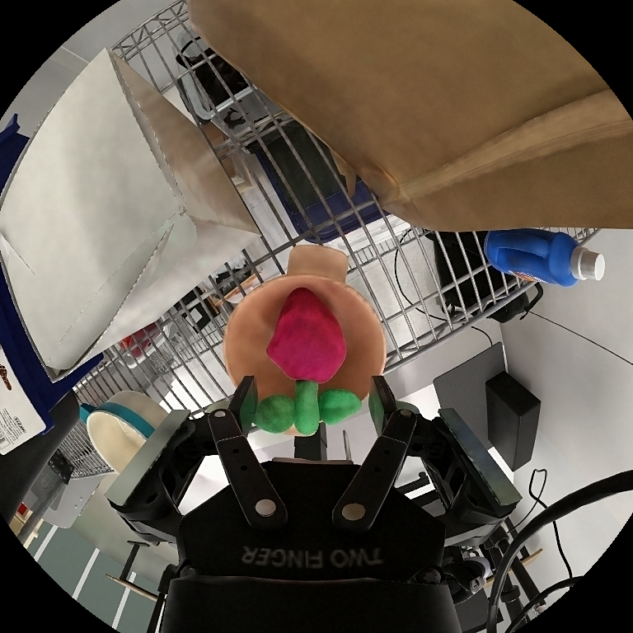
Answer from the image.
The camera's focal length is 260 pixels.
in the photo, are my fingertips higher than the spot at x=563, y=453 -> Yes.
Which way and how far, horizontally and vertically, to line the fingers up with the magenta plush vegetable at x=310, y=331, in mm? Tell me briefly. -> Slide 2 mm left and 24 mm up.
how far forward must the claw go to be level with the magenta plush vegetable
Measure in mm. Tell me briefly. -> Still 32 mm.
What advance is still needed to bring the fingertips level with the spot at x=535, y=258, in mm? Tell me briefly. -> 13 mm forward.
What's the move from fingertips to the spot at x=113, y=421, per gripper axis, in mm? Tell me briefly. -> It needs 277 mm left, 124 mm down and 63 mm forward.
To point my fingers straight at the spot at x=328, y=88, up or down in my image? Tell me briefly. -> Up, in the image.
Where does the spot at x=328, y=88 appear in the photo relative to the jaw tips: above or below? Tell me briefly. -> In the photo, the spot at x=328, y=88 is above the jaw tips.
